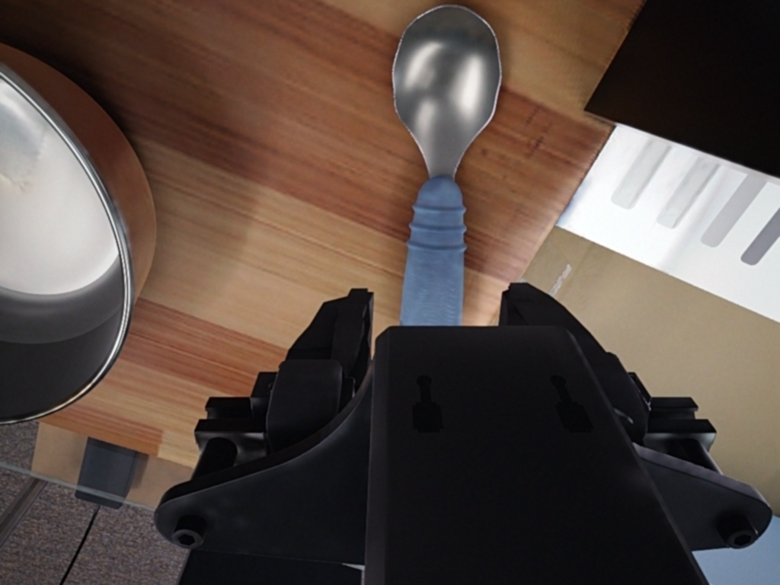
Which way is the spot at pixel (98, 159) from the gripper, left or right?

left

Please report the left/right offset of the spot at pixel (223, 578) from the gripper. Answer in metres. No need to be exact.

left: 0.15 m

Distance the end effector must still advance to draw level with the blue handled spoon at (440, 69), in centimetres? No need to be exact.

approximately 5 cm

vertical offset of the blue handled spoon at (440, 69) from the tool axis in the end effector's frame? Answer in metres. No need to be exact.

up: 0.06 m

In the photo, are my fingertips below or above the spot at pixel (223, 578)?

above

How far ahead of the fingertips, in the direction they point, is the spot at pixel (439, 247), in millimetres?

approximately 35 mm

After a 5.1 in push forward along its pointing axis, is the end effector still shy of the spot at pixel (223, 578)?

yes

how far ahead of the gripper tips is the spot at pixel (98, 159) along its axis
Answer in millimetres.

approximately 16 mm

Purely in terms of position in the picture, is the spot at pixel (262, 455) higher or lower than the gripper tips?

lower

